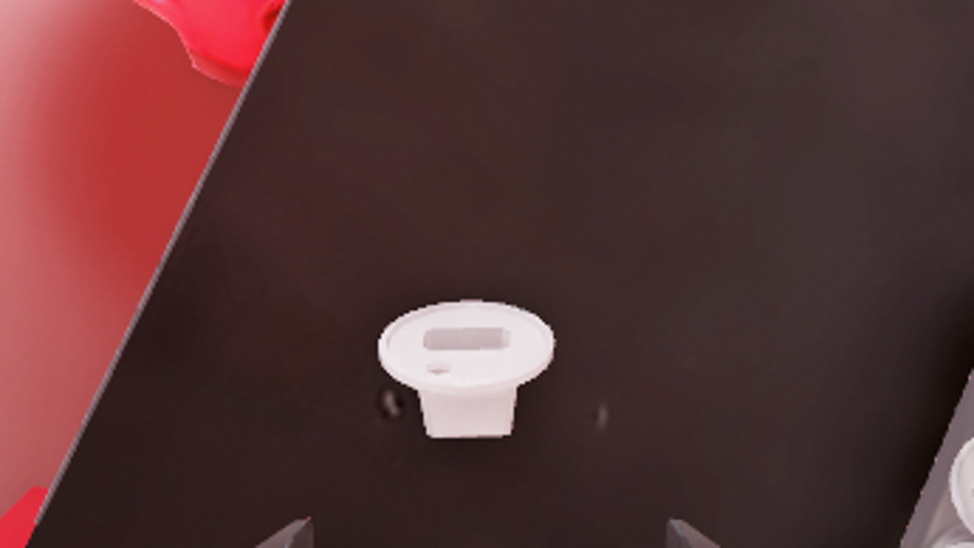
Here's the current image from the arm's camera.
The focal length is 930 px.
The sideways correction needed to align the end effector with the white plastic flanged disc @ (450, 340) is 0.009 meters to the left.
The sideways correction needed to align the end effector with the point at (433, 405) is 0.012 meters to the left.
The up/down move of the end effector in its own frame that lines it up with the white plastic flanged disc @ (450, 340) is 0.010 meters up.
